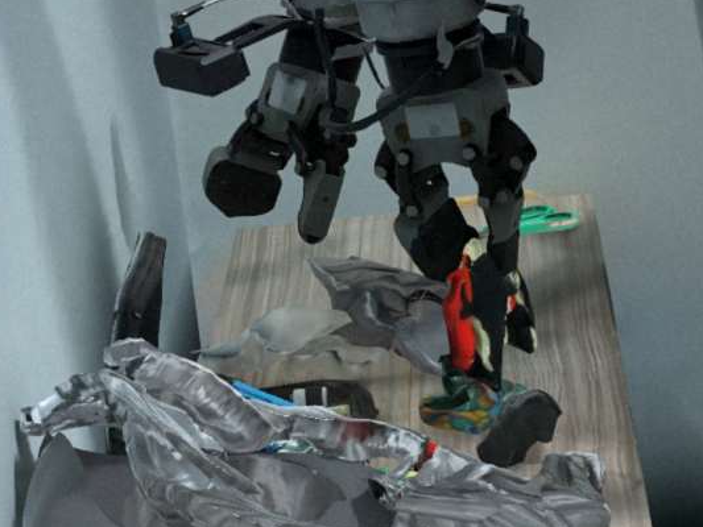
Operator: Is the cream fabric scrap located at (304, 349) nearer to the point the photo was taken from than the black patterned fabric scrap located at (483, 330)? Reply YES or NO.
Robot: NO
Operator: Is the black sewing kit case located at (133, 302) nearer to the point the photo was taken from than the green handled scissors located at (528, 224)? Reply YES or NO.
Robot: YES
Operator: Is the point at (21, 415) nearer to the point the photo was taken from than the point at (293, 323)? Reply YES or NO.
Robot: YES
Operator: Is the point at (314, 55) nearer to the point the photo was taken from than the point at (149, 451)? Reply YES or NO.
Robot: NO
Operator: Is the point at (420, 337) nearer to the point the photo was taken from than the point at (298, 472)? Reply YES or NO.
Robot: NO
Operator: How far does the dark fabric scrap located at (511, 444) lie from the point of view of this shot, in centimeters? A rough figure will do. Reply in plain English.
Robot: In this image, the depth of the dark fabric scrap located at (511, 444) is roughly 203 centimeters.
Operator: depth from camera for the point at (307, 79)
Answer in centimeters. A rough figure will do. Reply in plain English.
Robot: Judging by eye, the point at (307, 79) is 222 centimeters from the camera.
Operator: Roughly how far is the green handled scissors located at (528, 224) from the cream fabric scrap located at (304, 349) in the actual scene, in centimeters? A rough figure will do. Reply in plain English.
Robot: Taking depth into account, the green handled scissors located at (528, 224) and the cream fabric scrap located at (304, 349) are 37 centimeters apart.
